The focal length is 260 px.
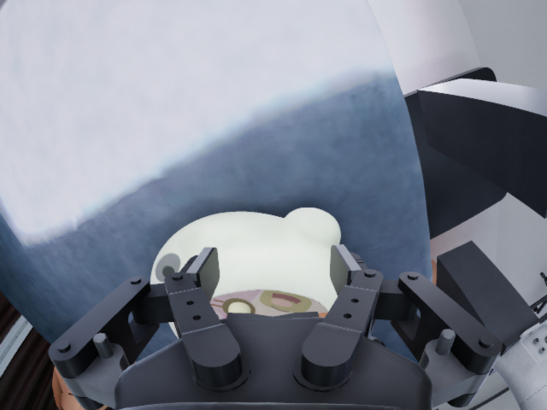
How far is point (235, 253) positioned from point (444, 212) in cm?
94.0

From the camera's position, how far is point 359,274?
0.10m

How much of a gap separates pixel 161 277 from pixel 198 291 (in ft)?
0.47

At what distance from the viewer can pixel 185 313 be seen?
7.2 centimetres

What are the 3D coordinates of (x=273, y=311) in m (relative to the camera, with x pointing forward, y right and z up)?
(0.193, 0.000, -0.083)

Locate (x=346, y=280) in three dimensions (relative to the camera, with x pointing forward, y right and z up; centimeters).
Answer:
(11.3, 3.4, -3.5)

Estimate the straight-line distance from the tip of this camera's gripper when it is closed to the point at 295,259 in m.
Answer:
0.04

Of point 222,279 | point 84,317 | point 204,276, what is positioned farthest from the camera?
point 222,279

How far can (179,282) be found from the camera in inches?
3.97

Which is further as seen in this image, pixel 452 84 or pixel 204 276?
pixel 452 84

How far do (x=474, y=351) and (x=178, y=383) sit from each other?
7.9 centimetres

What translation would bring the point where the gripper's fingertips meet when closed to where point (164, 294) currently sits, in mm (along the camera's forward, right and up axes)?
(-50, -47, -4)

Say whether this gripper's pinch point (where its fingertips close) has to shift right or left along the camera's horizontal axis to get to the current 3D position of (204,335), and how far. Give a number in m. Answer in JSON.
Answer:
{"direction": "left", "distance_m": 0.018}

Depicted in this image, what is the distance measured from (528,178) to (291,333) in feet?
1.29

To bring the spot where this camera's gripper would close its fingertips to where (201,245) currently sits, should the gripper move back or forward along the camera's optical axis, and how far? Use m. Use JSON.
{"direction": "forward", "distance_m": 0.039}

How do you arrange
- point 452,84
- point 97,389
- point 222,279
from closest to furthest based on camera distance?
point 97,389
point 222,279
point 452,84

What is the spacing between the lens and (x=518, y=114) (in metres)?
0.22

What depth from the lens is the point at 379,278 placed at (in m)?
0.10

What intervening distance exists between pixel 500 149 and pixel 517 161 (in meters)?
0.04

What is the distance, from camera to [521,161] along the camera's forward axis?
0.24 m

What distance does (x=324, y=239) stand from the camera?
19.2cm

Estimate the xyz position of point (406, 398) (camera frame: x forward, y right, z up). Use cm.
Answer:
(4.2, 3.0, -4.4)

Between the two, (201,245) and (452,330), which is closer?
(452,330)

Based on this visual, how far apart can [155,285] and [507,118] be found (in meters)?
0.43

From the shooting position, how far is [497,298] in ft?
1.52

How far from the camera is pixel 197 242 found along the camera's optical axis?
18.9cm

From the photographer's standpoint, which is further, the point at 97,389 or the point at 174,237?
the point at 174,237
